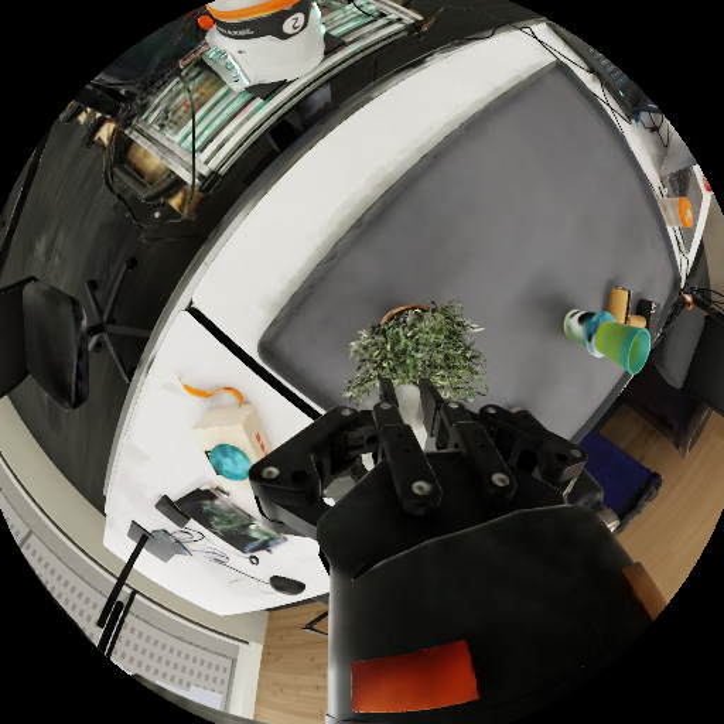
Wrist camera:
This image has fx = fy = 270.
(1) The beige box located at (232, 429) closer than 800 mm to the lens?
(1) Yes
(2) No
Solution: (1) Yes
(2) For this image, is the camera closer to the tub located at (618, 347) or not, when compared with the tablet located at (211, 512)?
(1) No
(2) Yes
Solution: (2) Yes
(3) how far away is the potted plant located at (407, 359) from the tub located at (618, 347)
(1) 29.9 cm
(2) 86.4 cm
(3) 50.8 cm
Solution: (1) 29.9 cm
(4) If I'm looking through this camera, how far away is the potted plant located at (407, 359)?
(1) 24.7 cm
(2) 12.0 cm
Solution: (1) 24.7 cm
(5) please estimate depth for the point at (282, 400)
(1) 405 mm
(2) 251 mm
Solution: (1) 405 mm
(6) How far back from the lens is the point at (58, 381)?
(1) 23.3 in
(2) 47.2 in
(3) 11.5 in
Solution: (1) 23.3 in
